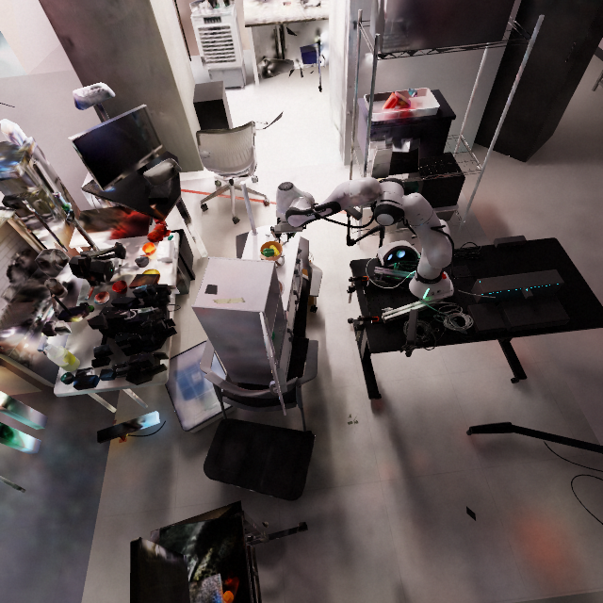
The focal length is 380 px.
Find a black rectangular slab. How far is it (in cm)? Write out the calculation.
Pixel: (265, 469)
Opposite edges: (210, 447), (308, 468)
Size in pixels = √((308 − 210)² + (468 − 447)²) = 100 px
Physical size ≈ 55.7 cm
Depth = focal length × physical size ÷ size in pixels = 380 × 55.7 ÷ 100 = 211.7 cm
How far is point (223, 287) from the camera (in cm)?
152.5
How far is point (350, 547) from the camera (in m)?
2.054
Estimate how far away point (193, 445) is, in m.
2.419
